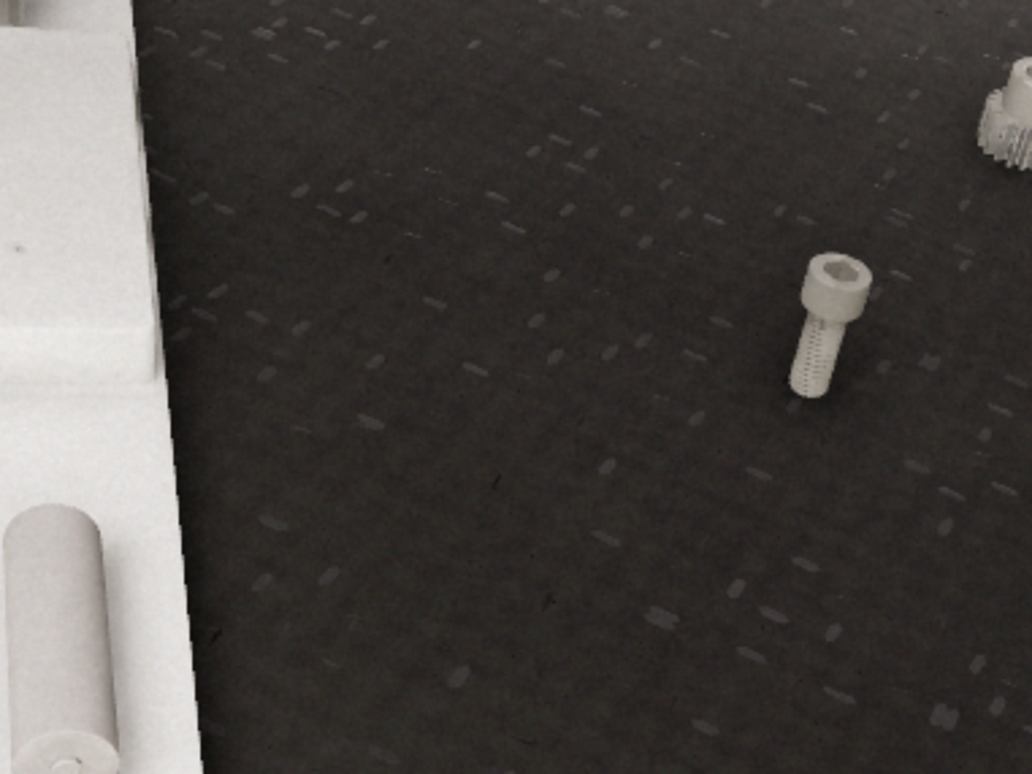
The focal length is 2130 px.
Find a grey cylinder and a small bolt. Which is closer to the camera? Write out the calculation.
Grey cylinder: at (63, 691), depth ≈ 31.0 cm
Small bolt: at (813, 363), depth ≈ 42.9 cm
Comparison: 31.0 < 42.9
Closer: grey cylinder
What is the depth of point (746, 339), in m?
0.446
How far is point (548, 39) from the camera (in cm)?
52.5
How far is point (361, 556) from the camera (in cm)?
37.6
